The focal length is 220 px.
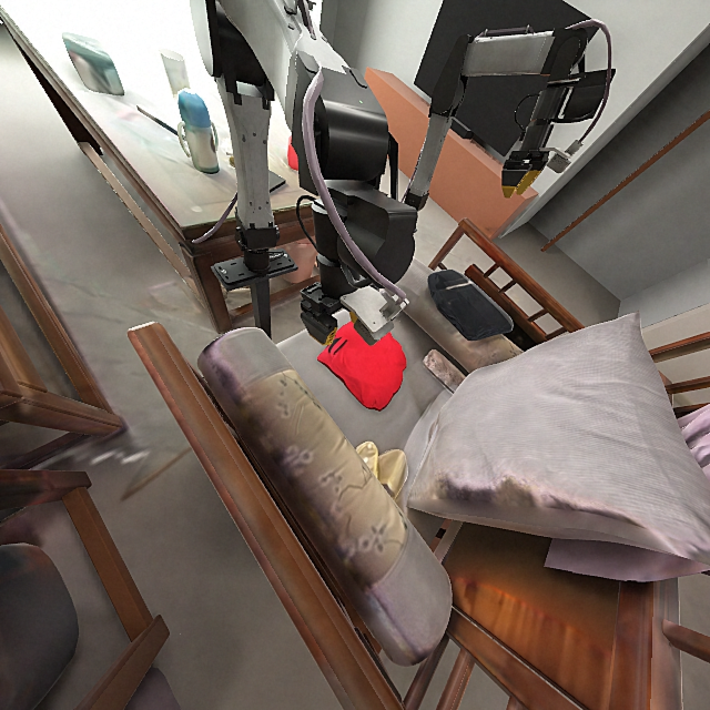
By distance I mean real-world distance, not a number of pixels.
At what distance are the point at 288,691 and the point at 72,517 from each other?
76.3 cm

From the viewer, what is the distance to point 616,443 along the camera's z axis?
281 mm

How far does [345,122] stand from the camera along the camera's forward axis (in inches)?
6.97

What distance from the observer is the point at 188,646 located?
1.913 feet

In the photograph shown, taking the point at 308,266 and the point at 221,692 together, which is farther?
the point at 308,266

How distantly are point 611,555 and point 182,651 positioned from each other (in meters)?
0.99

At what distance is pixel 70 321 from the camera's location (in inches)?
32.51

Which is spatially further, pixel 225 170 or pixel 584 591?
pixel 225 170

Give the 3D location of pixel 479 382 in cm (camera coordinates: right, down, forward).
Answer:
(30.3, 6.6, 52.5)

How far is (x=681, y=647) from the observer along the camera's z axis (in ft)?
0.66

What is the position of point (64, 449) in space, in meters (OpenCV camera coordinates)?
(-0.877, 0.287, 0.655)

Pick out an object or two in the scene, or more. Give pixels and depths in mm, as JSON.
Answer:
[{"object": "bolster cushion", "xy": [353, 501], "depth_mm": 341}, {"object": "tall bottle", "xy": [200, 144], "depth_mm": 608}, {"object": "drinking glass", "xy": [176, 64], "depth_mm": 712}, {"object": "green white container", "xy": [95, 71], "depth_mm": 646}, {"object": "grey cushion", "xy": [605, 448], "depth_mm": 279}, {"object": "dark folded cloth", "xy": [472, 322], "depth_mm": 585}]

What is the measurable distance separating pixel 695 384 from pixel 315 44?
754 millimetres

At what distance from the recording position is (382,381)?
1.942 ft

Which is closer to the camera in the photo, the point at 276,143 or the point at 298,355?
the point at 298,355

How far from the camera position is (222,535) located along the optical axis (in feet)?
2.29

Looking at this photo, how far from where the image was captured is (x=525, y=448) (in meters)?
0.33

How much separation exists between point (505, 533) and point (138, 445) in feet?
3.48
